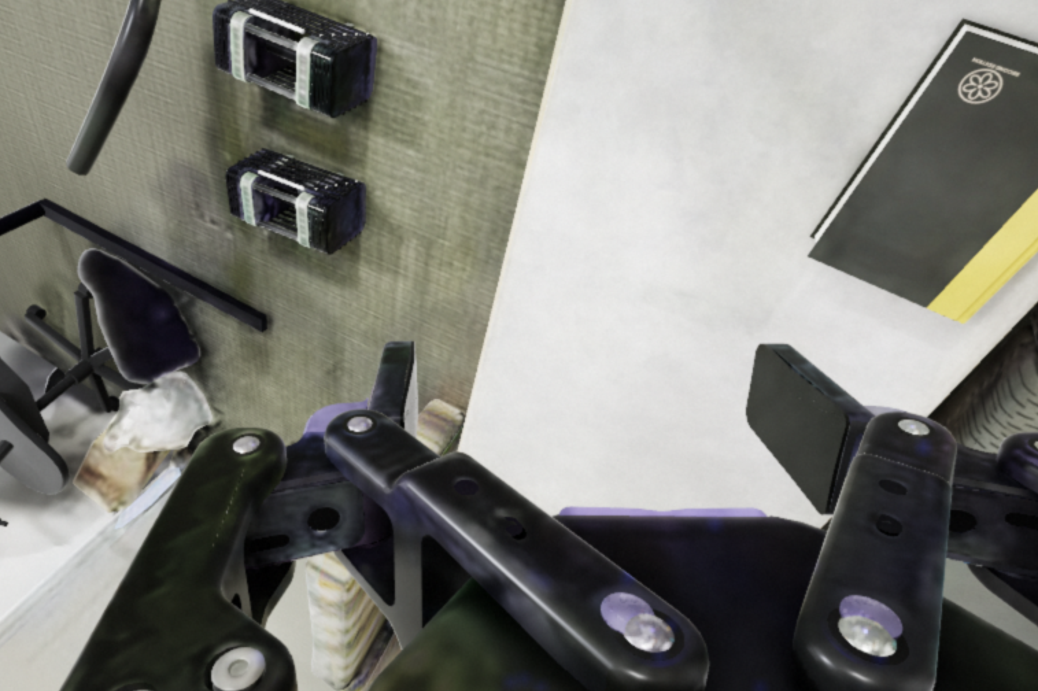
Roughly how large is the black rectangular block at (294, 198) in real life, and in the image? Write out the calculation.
Physical span ≈ 35.7 cm
Edge pixels: (226, 173), (364, 225)
Span in pixels = √((364 - 226)² + (225 - 173)²) = 147 px
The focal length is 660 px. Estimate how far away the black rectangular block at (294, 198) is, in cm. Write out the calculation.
Depth = focal length × physical span / span in pixels = 660 × 35.7 / 147 = 160.3 cm
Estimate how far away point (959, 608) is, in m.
0.079
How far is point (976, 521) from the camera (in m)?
0.108
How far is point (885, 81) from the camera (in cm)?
62.6
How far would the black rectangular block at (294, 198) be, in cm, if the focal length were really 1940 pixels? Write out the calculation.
Depth = focal length × physical span / span in pixels = 1940 × 35.7 / 147 = 471.1 cm
